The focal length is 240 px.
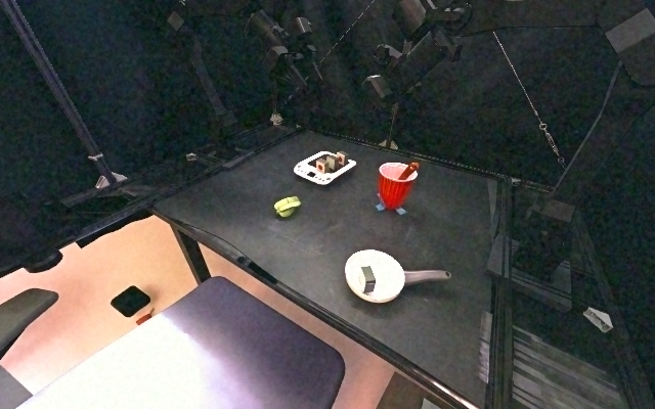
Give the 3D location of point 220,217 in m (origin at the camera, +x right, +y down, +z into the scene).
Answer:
(-0.282, 0.034, 0.642)

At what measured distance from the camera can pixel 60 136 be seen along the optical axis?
62.4cm

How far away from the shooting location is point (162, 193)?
27.23 inches

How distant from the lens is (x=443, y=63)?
0.79 meters

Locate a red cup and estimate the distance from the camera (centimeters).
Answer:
(401, 189), 63.6 centimeters

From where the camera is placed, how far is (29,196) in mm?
630

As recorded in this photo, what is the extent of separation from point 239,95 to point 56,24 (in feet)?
1.75

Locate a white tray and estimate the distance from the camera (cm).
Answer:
(307, 165), 82.2 cm

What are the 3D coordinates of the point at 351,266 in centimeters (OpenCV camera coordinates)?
(5.1, 13.1, 51.4)

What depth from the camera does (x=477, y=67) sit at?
747mm

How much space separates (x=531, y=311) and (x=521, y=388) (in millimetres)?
157

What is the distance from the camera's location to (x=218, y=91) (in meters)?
0.95

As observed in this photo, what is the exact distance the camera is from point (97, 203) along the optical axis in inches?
29.11

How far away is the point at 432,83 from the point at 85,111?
102.5 centimetres

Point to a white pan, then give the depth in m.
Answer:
[390, 281], 0.495 m

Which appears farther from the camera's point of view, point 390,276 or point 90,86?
point 90,86

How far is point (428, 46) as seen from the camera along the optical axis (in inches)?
17.74

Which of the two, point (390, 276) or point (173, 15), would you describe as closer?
point (390, 276)

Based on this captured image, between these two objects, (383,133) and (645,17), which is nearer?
(645,17)

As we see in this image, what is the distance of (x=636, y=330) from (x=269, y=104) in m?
1.37
